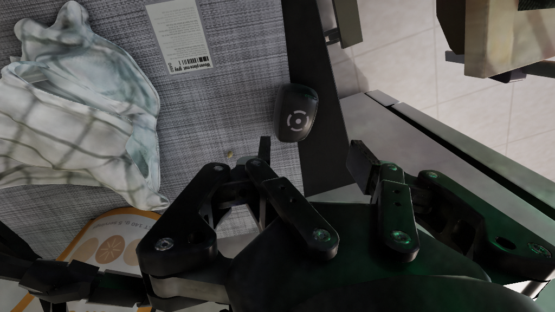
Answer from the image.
how far should the hand go to the side and up or down to be in front of the surface at (x=241, y=64)
56 mm left, then 46 mm up
Is the checkered dish towel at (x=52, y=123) positioned to the left or right of the gripper in this frame?
left
Side of the surface at (x=185, y=160) with respect to the end effector: left or right?
left
